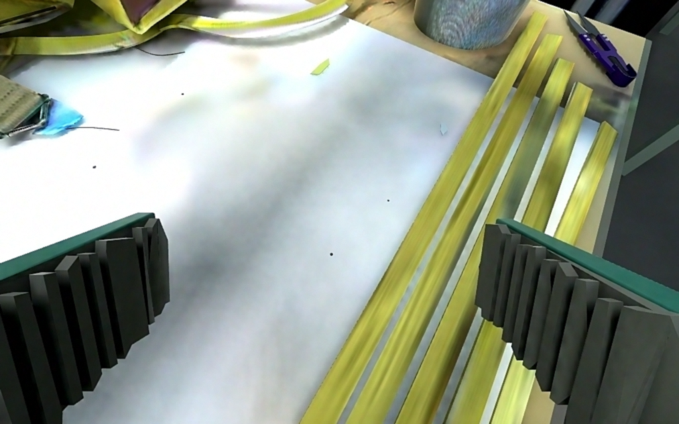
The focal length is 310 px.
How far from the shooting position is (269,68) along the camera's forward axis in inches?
10.18

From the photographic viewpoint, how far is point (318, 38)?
0.28 m

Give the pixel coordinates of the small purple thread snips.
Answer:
(619, 69)

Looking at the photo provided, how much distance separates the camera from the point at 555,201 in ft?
0.68

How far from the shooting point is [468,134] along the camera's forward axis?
0.23 metres

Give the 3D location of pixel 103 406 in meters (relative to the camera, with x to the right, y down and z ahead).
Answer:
(-0.112, 0.092, 0.147)

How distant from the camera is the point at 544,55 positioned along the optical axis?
273 millimetres

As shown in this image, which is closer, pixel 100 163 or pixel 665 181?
pixel 100 163

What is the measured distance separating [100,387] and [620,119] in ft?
1.28

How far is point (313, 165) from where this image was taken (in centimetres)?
21.5

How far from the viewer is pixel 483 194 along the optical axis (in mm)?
202

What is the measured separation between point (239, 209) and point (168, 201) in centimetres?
4.6

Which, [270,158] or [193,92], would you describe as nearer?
[270,158]

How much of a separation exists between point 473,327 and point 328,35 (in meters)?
0.26

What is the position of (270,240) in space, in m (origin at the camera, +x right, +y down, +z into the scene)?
(-0.042, 0.017, 0.188)

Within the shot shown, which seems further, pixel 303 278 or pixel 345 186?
pixel 345 186

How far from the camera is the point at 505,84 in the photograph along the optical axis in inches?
9.96

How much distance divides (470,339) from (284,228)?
122 mm

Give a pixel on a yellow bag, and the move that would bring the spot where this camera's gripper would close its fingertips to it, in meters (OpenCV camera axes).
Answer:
[154, 12], offset (-0.131, -0.158, 0.144)

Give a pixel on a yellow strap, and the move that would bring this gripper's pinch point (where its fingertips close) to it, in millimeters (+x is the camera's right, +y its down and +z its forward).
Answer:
(569, 129), offset (175, -75, 151)
